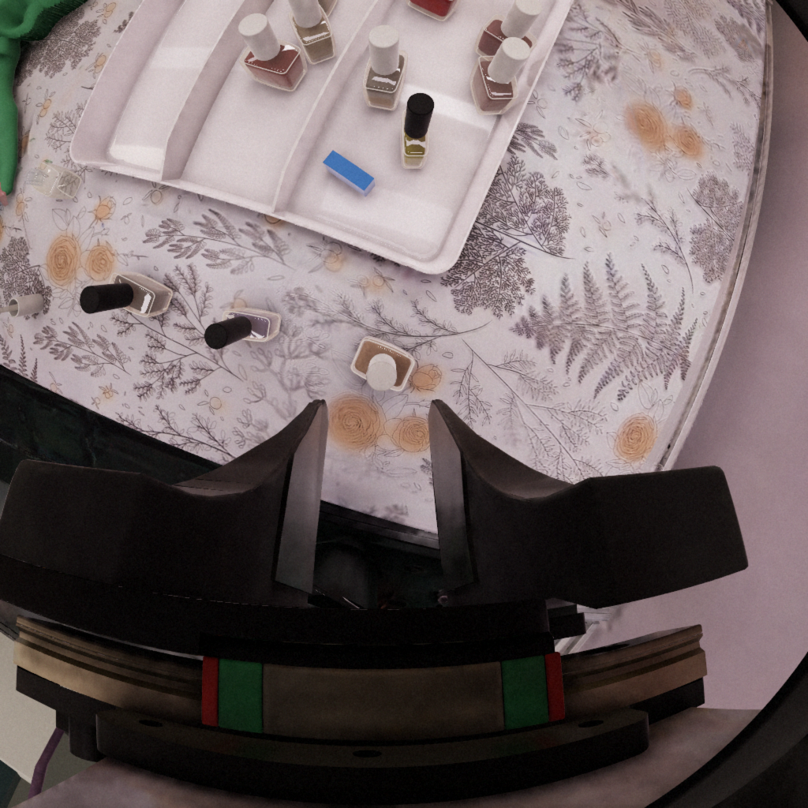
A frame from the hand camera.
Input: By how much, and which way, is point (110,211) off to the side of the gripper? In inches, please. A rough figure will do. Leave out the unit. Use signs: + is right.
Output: -8
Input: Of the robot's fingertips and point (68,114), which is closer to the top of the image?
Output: point (68,114)
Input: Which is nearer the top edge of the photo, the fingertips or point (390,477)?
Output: the fingertips
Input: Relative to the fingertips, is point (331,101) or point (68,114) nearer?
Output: point (331,101)
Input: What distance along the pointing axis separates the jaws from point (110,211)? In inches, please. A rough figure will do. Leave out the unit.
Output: 6
